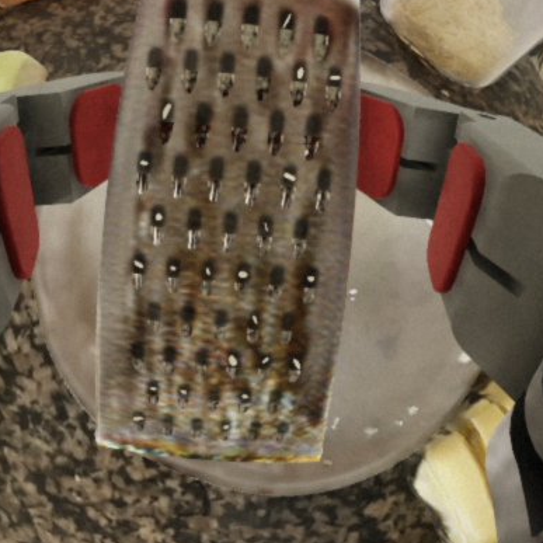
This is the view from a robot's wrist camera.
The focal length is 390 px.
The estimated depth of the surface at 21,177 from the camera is 6.7 centimetres.
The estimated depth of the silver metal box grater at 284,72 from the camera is 9.7 centimetres.
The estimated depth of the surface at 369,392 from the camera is 24.5 centimetres.
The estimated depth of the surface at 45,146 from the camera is 9.2 centimetres.
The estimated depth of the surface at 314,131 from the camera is 10.4 centimetres.
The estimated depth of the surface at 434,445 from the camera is 22.1 centimetres.
